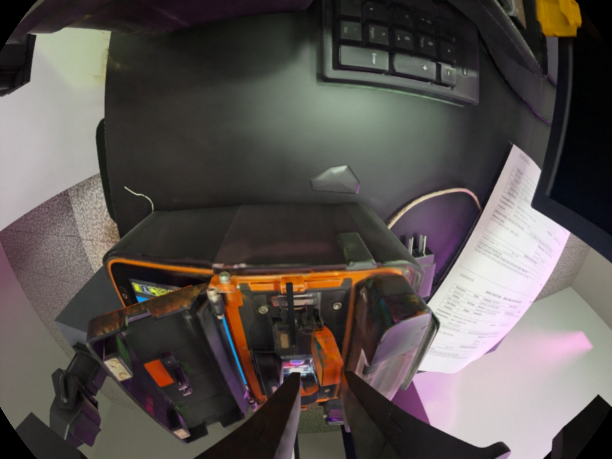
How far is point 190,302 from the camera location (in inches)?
3.69

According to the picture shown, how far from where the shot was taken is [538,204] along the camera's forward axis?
14.0 cm

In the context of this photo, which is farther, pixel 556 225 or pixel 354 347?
pixel 556 225

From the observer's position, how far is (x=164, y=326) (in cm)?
11.2

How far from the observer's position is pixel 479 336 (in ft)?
0.816

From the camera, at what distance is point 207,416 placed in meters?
0.141

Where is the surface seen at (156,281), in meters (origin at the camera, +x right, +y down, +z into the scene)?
(-0.086, 0.030, 0.120)

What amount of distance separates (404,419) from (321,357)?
2.11 inches

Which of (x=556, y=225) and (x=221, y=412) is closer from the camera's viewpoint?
(x=221, y=412)

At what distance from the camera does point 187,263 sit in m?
0.114

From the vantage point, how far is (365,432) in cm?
6.1

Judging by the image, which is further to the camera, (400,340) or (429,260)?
(429,260)

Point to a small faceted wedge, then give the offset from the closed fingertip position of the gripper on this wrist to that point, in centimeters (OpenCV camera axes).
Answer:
(342,176), offset (2.1, -11.0, 8.3)

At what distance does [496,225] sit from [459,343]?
16.2 cm

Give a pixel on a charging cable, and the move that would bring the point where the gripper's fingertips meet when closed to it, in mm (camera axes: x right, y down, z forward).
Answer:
[427,196], offset (97, -97, 90)

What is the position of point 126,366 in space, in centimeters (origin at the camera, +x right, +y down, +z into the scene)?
(-8.4, 6.4, 7.9)

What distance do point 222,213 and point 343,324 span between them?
0.115 m

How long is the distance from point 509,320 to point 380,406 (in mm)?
348

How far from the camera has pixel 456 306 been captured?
22.6cm
